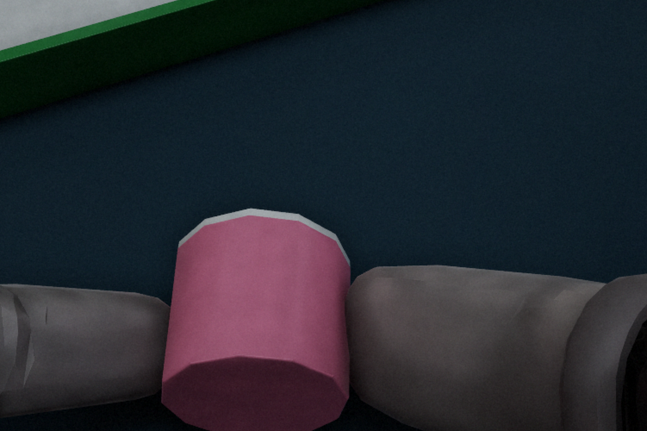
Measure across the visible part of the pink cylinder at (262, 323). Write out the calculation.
Physical size ≈ 2.4 cm
Edge pixels: (169, 316), (346, 330)
Size in pixels = √((346 - 169)² + (330 - 316)²) = 178 px
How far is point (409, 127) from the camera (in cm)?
13.1
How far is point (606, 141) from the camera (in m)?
0.129
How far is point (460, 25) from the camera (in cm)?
14.8
